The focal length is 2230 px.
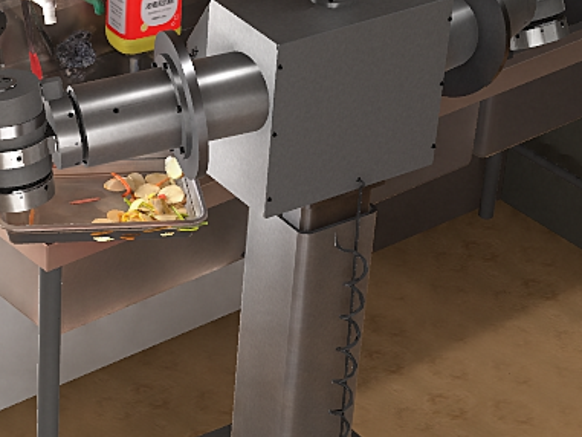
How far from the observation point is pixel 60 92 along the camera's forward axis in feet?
10.296

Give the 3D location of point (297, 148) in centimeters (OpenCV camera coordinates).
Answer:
(0.9, -10.1, 325.7)

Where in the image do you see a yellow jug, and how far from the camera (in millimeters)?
(132, 5), 4192 millimeters

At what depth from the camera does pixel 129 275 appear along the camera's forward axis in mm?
3931

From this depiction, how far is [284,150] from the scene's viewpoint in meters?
3.243

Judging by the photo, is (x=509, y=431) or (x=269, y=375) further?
(x=509, y=431)

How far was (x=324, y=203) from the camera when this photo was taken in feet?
11.027

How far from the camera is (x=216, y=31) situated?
3.258 m

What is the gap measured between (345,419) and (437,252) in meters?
1.786

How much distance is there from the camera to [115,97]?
3.140 metres

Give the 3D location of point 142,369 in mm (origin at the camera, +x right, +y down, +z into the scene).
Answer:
(-323, 328, 4853)

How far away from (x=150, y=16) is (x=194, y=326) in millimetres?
970

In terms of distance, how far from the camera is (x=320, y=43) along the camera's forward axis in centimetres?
318.3

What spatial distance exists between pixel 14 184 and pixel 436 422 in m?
1.848

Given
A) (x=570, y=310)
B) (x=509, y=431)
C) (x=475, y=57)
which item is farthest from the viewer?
(x=570, y=310)

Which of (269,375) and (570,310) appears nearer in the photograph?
(269,375)

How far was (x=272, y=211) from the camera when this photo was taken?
3289 millimetres

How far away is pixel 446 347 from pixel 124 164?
4.505 feet
